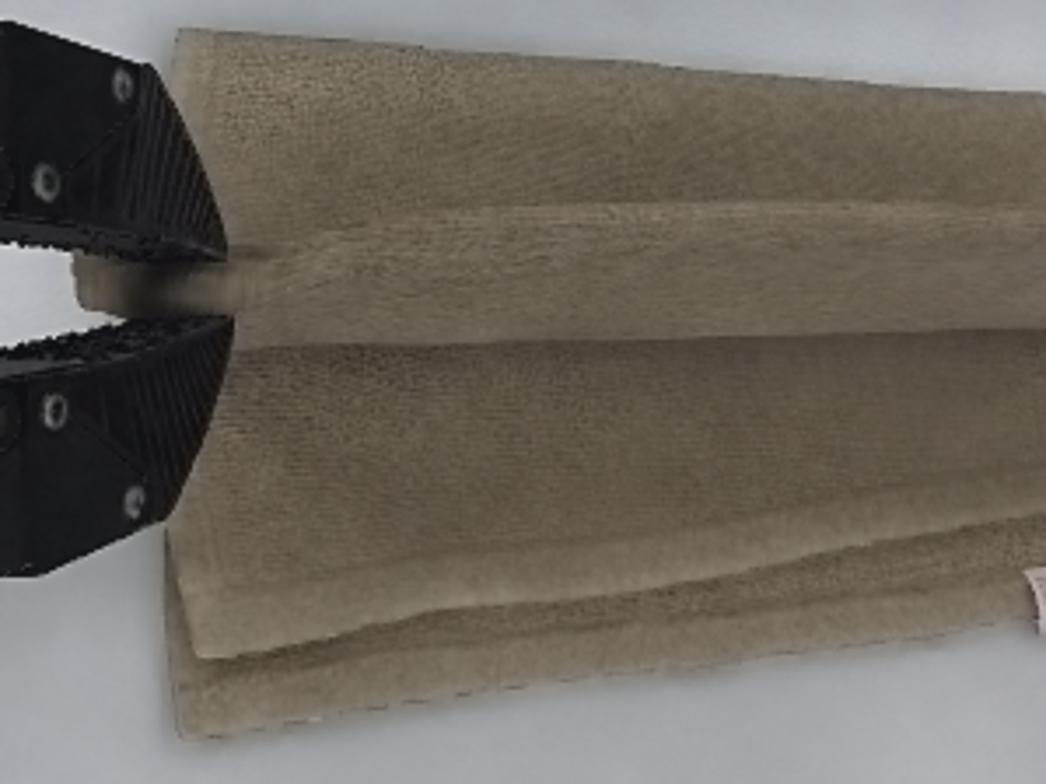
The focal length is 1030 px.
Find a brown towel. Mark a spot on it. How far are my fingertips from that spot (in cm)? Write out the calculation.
Where the fingertips would meet: at (200, 286), depth ≈ 20.4 cm
Brown towel: at (813, 435), depth ≈ 33.4 cm
Ahead = object depth − fingertip depth = 33.4 − 20.4 = 13.0 cm
Right of the fingertips ≈ 15.2 cm
Down from the fingertips ≈ 5.2 cm
Distance = √(ahead² + right² + down²) = √(13.0² + 15.2² + 5.2²) = 20.7 cm
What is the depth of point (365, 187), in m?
0.311
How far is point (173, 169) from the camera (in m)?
0.171
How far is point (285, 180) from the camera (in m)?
0.305
